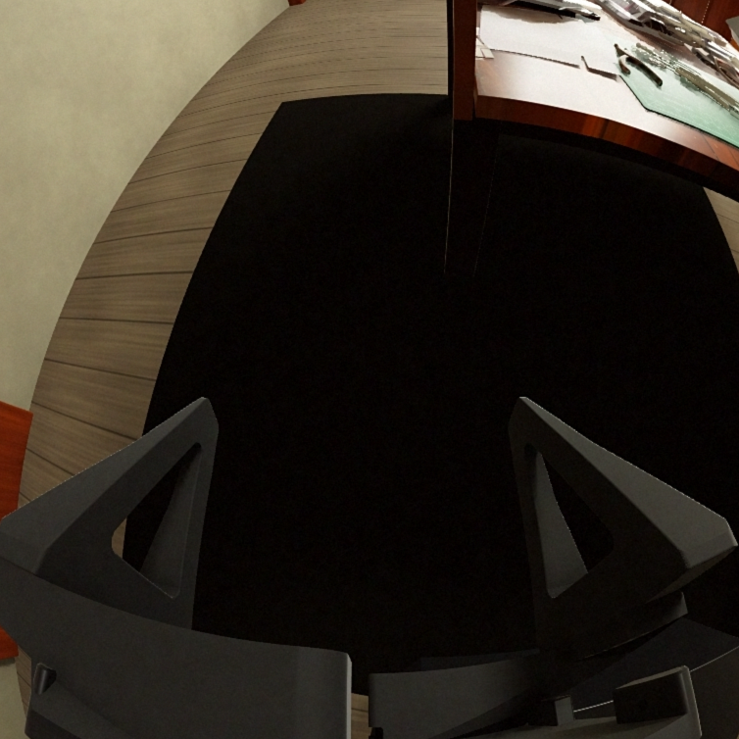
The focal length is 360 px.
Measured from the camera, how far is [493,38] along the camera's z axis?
317 millimetres

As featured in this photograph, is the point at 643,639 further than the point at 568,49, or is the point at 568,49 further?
the point at 568,49

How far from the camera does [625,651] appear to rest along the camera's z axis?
0.193ft

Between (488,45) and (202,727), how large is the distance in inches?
21.96

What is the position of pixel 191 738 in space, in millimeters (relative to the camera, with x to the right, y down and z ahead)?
(-21, 44, 23)

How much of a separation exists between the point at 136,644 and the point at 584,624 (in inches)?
3.58

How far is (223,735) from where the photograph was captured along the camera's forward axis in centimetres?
2.4

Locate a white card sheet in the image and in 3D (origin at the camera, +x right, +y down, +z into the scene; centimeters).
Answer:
[540, 28], at (25.5, -50.5, 32.5)

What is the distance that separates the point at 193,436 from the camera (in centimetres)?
9.7

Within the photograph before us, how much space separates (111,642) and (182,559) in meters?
0.060

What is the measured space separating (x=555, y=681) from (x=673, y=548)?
0.180ft

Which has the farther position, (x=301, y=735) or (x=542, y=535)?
(x=542, y=535)

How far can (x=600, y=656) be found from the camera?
0.060 metres

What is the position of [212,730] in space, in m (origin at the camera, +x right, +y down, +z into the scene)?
(-0.018, 0.042, 0.024)

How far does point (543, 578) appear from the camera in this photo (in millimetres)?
84

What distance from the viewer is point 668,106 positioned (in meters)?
0.248

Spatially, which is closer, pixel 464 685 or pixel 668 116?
pixel 464 685

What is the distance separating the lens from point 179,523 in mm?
91
